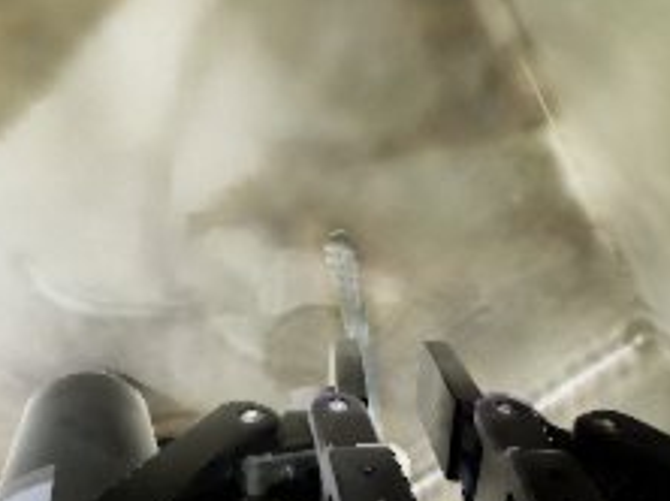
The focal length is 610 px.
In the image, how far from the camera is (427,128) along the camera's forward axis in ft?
0.838

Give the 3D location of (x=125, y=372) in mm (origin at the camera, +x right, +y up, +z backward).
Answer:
(-99, -58, -266)

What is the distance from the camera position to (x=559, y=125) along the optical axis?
0.268 metres

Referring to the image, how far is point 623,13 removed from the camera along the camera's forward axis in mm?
178

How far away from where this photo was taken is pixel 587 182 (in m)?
0.287

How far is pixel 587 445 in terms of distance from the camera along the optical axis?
12.0cm

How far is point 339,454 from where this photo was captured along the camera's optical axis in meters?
0.098

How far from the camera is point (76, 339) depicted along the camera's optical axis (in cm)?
25.0

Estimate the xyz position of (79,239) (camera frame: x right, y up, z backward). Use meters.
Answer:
(-0.101, 0.002, -0.230)

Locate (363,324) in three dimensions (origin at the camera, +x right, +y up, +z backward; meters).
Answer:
(0.011, -0.037, -0.283)

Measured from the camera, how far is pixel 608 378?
35.3 cm

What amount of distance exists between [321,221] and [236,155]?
0.047 metres

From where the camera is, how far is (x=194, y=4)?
0.679 feet
